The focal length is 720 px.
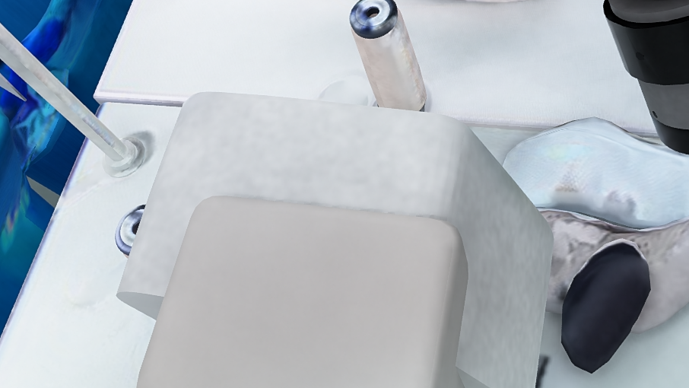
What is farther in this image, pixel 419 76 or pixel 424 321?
pixel 419 76

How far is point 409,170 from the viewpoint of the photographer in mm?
294

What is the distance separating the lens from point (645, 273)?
0.424 m

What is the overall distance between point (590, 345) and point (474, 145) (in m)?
0.174

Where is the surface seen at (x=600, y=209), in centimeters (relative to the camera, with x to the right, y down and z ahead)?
(16.8, 1.0, 46.8)

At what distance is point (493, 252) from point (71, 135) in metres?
0.709

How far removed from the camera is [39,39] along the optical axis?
671mm

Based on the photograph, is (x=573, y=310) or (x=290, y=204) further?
(x=573, y=310)

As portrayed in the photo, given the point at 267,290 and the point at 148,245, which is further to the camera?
the point at 148,245

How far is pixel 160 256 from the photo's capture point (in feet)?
1.004

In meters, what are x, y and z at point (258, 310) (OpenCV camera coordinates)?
(-0.033, 0.044, 0.272)

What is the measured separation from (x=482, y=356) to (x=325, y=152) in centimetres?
11.0

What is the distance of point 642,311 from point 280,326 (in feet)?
0.853

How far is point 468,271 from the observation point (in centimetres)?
29.8

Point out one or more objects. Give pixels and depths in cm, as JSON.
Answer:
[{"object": "beige thread spool", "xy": [396, 59], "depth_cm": 48.9}]

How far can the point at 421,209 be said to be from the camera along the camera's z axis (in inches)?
11.25

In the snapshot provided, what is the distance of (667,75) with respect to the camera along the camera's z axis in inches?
11.10

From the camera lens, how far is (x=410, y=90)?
0.523 meters
